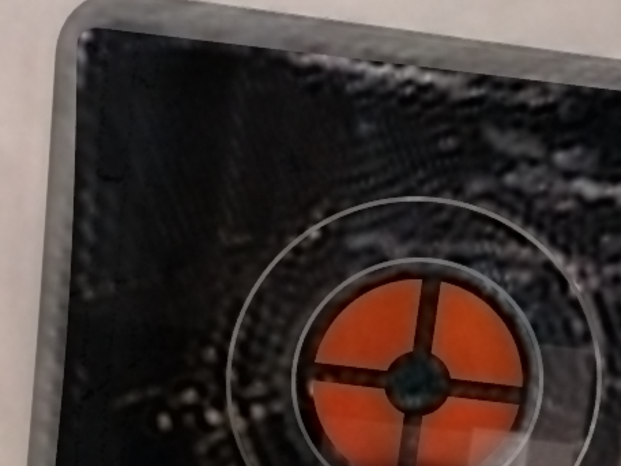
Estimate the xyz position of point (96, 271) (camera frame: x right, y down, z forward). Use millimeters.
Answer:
(-50, 10, 175)

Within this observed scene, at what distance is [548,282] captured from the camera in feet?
0.55

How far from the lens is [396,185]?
170 millimetres

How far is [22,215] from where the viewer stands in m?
0.18

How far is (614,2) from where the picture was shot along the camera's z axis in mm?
171

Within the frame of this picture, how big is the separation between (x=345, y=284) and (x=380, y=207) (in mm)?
20

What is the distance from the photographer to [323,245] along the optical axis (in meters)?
0.17

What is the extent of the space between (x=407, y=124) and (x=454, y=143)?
0.038 ft

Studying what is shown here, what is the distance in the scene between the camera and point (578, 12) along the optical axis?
172 mm

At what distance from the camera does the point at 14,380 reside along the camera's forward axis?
0.593ft

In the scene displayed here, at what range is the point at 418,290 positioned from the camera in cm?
17.1

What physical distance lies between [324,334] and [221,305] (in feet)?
0.08

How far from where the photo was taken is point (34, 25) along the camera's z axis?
179 millimetres

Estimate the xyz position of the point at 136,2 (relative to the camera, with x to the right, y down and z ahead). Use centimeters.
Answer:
(-3.9, -5.2, 17.3)

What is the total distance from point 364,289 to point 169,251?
0.154ft

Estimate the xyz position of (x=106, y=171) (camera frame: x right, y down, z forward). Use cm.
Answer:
(-4.7, -1.4, 17.4)
